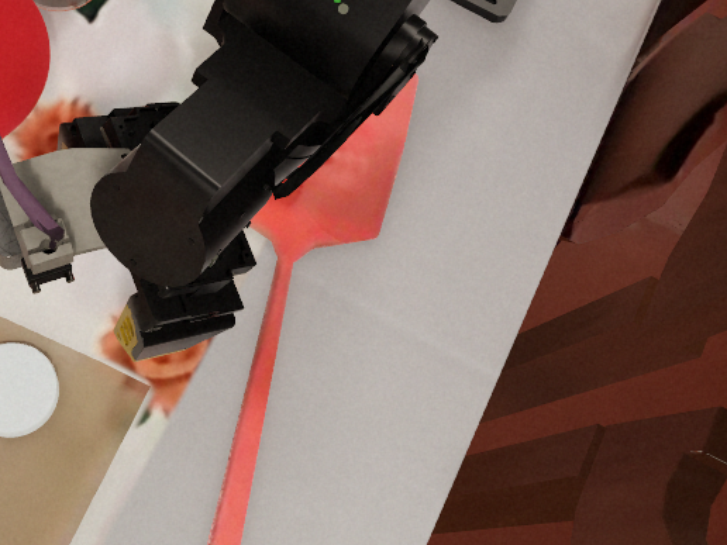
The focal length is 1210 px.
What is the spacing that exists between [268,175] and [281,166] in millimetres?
32

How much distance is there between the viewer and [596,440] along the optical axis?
631 millimetres

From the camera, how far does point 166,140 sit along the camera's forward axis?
0.47m

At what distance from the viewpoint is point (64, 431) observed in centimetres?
73.1

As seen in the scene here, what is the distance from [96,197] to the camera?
19.47 inches

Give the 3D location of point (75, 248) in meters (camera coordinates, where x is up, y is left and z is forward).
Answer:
(0.011, 0.136, 0.566)

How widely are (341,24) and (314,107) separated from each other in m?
0.04

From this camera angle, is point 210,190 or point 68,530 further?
point 68,530

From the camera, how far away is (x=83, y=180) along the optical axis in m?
0.58

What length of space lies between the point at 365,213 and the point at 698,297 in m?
0.26

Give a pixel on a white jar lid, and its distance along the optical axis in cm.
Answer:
(4,379), 72.1 cm

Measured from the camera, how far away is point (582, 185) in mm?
900

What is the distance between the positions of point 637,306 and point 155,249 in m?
0.30

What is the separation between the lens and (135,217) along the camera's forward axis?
1.610 ft

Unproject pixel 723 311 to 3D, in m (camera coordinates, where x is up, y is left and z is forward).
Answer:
(-0.020, -0.180, 0.611)

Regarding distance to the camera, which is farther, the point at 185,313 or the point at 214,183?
the point at 185,313

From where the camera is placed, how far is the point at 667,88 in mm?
841

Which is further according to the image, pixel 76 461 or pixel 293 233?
pixel 293 233
